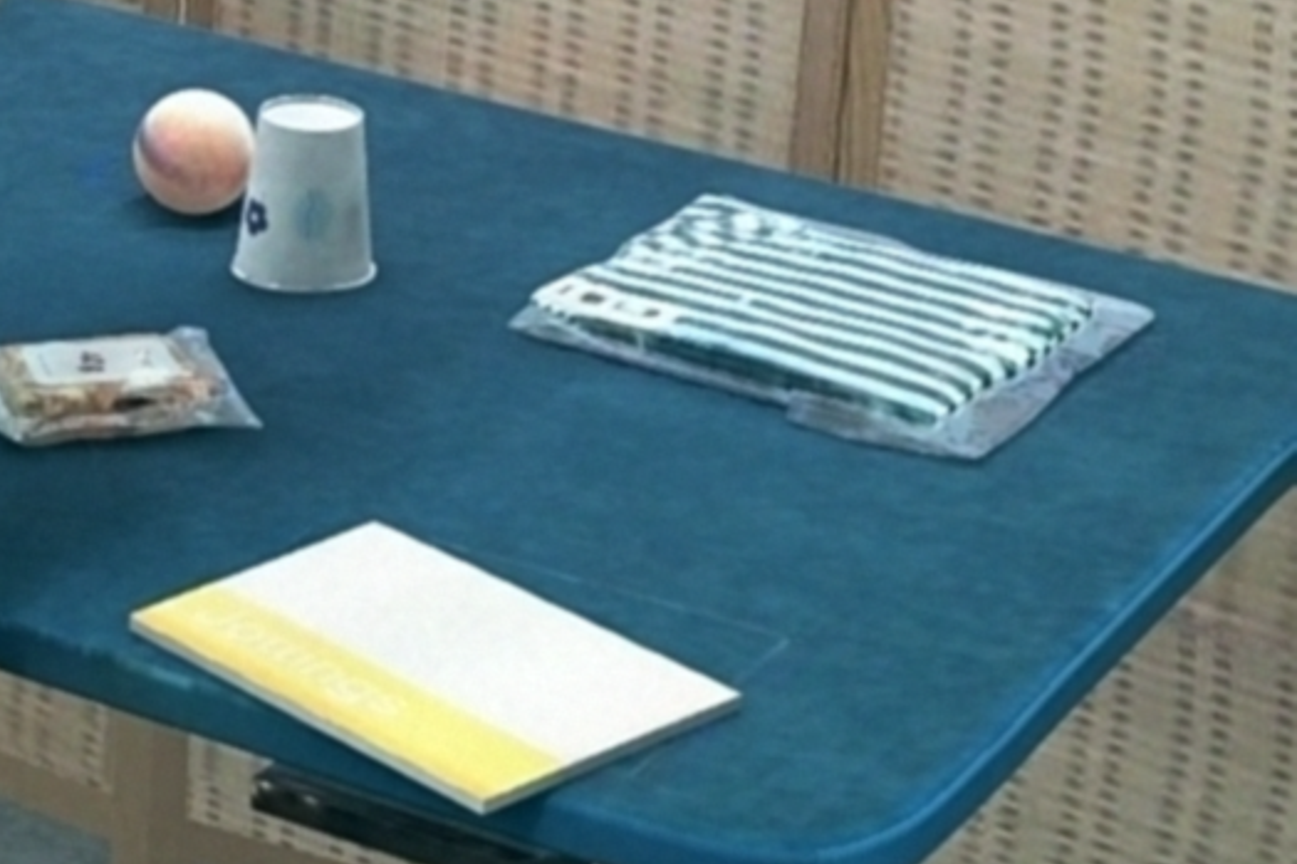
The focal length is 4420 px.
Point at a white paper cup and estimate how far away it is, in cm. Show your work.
Pixel: (318, 162)
Endpoints: (304, 97), (304, 291)
Size in pixels = 291 - 97 = 194 px
Physical size: about 10.2 cm
Depth = focal length * physical size / size in pixels = 4420 * 10.2 / 194 = 232.4 cm
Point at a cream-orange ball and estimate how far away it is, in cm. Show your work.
Pixel: (184, 169)
Endpoints: (194, 92), (194, 212)
Size in pixels = 212 - 92 = 120 px
Physical size: about 6.2 cm
Depth = focal length * physical size / size in pixels = 4420 * 6.2 / 120 = 228.4 cm
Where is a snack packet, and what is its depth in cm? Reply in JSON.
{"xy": [8, 394], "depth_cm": 203.1}
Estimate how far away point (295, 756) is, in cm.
180.6
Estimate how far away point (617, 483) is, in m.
2.031
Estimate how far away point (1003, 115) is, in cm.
265.7
